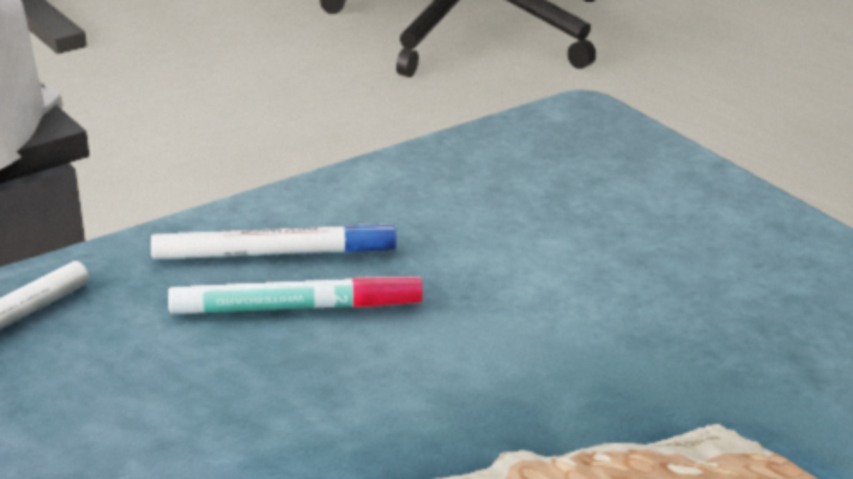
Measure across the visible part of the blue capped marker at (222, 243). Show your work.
Physical size ≈ 11.2 cm
Opposite edges: (151, 246), (344, 239)
Size in the image = √((344 - 151)² + (246 - 239)²) = 193 px
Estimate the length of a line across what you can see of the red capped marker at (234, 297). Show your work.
Physical size ≈ 10.1 cm
Opposite edges: (168, 300), (353, 292)
Size in the image = √((353 - 168)² + (300 - 292)²) = 185 px
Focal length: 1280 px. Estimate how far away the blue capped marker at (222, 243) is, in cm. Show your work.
Depth = focal length × physical size / size in the image = 1280 × 11.2 / 193 = 74.3 cm
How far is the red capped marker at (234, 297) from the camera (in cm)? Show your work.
Depth = focal length × physical size / size in the image = 1280 × 10.1 / 185 = 69.9 cm
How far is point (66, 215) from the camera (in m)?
0.857
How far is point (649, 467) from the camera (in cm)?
57.4
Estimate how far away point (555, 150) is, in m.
0.855
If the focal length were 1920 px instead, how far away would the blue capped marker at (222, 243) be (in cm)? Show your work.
Depth = focal length × physical size / size in the image = 1920 × 11.2 / 193 = 111.4 cm
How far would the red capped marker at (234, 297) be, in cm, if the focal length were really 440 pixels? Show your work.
Depth = focal length × physical size / size in the image = 440 × 10.1 / 185 = 24.0 cm
